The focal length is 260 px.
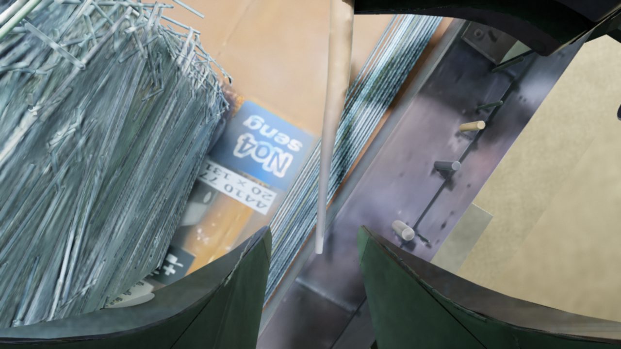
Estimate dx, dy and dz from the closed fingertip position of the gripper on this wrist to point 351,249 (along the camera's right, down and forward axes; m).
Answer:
(0.038, 0.050, 0.126)

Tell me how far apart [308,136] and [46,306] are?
24.1 cm

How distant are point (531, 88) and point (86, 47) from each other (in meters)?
0.33

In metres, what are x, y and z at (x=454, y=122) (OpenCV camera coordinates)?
(0.133, -0.048, 0.237)

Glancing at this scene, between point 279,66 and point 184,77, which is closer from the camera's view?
point 184,77

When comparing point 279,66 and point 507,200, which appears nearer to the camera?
point 279,66

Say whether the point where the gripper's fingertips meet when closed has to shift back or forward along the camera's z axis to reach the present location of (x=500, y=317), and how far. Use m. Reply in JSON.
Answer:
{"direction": "back", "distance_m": 0.081}

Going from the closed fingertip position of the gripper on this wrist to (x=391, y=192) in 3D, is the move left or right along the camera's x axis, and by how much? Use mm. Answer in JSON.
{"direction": "right", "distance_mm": 75}

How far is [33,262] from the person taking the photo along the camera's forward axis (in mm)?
139

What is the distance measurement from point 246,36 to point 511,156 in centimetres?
156.5

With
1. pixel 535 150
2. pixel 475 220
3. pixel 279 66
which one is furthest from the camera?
pixel 535 150

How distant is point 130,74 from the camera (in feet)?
0.47

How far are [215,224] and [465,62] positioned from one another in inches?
11.96

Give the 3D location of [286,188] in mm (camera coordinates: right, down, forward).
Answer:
(-27, 16, 294)

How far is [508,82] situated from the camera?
0.23 metres

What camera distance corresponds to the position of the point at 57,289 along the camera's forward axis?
6.25 inches

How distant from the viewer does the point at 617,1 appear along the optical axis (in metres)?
0.09

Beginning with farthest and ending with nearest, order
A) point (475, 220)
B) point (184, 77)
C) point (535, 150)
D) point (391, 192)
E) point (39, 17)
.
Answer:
point (535, 150) → point (475, 220) → point (391, 192) → point (184, 77) → point (39, 17)

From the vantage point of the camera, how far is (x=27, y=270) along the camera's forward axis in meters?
0.14

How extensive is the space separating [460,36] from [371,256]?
9.12 inches

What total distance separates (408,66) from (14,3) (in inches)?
11.37

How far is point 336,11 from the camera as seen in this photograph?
0.15m

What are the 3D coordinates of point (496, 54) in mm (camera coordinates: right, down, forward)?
(164, -106, 227)

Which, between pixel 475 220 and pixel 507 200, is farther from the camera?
pixel 507 200

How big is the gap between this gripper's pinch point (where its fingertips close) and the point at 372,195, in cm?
13.4

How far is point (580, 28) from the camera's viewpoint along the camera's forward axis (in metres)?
0.12

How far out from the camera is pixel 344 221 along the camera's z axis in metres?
0.24
